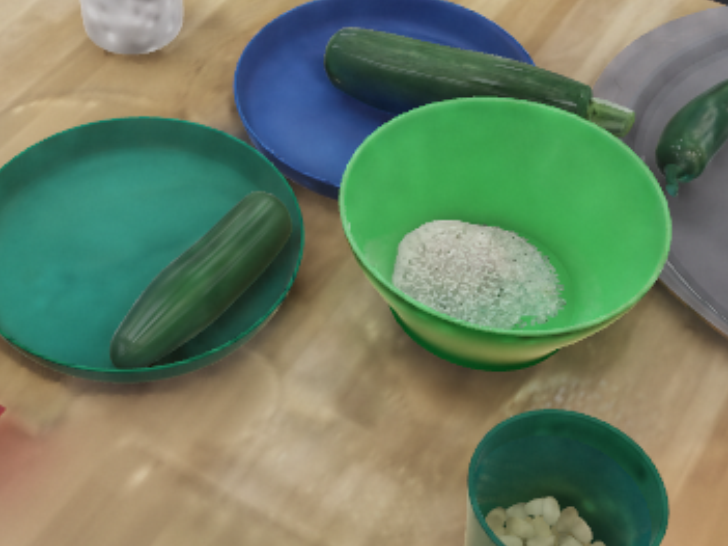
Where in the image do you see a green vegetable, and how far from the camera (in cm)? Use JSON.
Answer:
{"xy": [697, 135], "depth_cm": 66.2}

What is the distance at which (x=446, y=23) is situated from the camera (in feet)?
2.487

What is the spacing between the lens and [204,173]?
663mm

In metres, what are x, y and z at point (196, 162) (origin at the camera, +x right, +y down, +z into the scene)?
(-0.098, -0.064, 0.668)

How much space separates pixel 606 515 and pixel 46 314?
0.293 meters

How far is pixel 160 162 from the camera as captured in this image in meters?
0.666

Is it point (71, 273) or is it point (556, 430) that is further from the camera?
point (71, 273)

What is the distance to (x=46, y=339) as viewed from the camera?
0.577 m

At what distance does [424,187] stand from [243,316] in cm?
12.2

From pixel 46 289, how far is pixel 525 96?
0.917ft

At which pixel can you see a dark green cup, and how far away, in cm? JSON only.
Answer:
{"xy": [542, 451], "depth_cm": 49.5}

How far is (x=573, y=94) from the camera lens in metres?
0.641

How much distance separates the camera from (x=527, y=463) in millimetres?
500

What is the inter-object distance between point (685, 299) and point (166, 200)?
0.282m

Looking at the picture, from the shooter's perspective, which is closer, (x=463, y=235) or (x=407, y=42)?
(x=463, y=235)

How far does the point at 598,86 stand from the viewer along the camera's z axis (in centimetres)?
72.4

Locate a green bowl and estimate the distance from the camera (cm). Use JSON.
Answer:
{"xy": [446, 144], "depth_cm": 63.0}

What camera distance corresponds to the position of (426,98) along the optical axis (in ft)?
2.191

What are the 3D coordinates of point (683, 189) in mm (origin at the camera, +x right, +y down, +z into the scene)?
(179, -47, 683)

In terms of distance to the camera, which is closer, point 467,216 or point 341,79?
point 467,216
